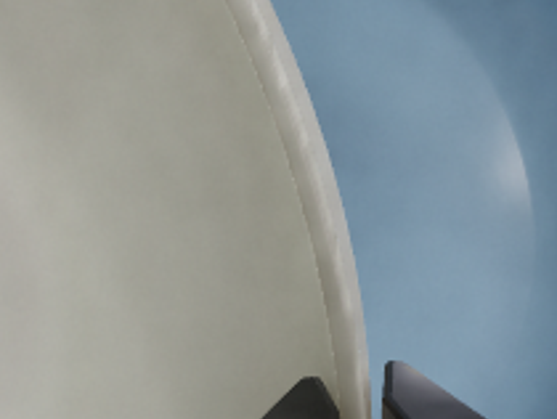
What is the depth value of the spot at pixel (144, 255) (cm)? 12.3 cm
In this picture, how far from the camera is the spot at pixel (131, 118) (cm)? 11.8 cm
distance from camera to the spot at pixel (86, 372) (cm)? 13.4 cm
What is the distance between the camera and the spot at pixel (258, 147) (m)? 0.108 m
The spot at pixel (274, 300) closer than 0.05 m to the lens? no
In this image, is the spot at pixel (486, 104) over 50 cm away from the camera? no
